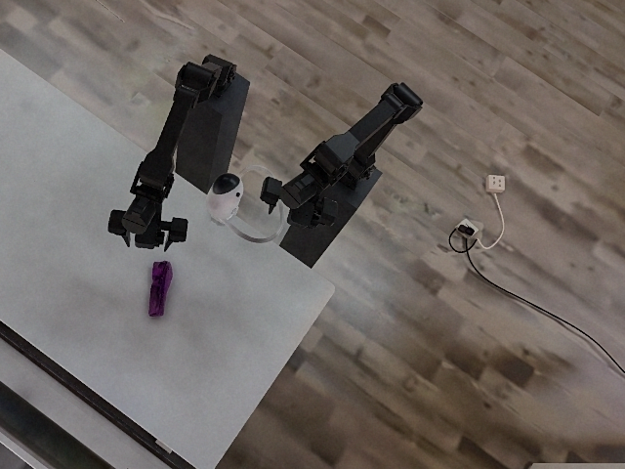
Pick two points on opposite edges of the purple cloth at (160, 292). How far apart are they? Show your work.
Physical size ≈ 14.6 cm
Opposite edges: (158, 316), (163, 260)
Size in the image = sqrt((163 - 158)^2 + (316 - 260)^2) = 56 px
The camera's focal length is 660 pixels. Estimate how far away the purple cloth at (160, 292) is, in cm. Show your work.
Depth = focal length * physical size / size in the image = 660 * 14.6 / 56 = 172.1 cm
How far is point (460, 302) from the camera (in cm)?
271.5
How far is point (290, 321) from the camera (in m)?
1.779
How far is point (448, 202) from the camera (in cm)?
286.0
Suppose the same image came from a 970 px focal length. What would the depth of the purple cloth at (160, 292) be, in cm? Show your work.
Depth = focal length * physical size / size in the image = 970 * 14.6 / 56 = 252.9 cm
